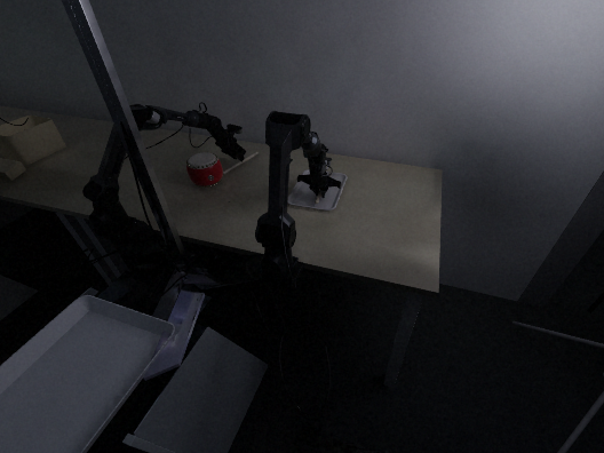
Q: The red drum located at (204, 163) is how far from the surface at (553, 237) in m? Just the number.
A: 1.57
Q: Please tell me the depth of the red drum located at (204, 163) as seen from the camera. (Unit: m) Just the number.
A: 1.24
Q: How far does the surface at (215, 76) lie from the point of view of this shot in m? Just the number.
A: 1.44
Q: How far off is the open box located at (40, 134) from whoever took this picture in m? Just the number.
A: 1.54
Q: Between the surface at (435, 208) and the open box located at (40, 134), how far is it in m? Just the number.
A: 1.82
Q: depth of the surface at (105, 312)
(Unit: m) Just the number.
A: 0.85
